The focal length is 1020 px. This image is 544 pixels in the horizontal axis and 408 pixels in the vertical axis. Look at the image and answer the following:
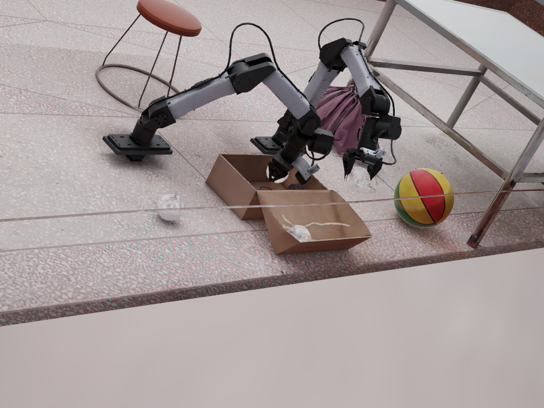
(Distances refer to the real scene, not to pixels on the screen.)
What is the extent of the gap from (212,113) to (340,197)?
0.655m

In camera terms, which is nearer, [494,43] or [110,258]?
[110,258]

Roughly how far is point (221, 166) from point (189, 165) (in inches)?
5.75

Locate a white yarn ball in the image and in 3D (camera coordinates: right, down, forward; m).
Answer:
(359, 173), at (0.265, -0.092, 3.078)

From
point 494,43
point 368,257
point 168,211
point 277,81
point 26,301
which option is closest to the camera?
point 26,301

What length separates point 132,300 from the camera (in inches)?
94.64

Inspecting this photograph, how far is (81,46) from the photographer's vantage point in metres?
3.561

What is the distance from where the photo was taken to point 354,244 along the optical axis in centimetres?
307.9

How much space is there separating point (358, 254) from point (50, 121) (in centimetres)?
101.1

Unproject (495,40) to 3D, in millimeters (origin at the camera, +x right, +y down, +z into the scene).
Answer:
(831, -608, 3782)

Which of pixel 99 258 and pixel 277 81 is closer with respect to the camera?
pixel 99 258

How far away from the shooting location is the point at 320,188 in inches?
125.61

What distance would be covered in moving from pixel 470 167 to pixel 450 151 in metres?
0.123

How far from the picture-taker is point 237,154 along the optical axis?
310.0 centimetres

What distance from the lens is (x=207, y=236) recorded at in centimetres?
281.7

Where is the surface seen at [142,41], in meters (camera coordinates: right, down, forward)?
(-0.491, -0.619, 3.862)

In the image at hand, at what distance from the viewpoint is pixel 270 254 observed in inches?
113.60

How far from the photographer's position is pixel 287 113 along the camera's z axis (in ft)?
11.088
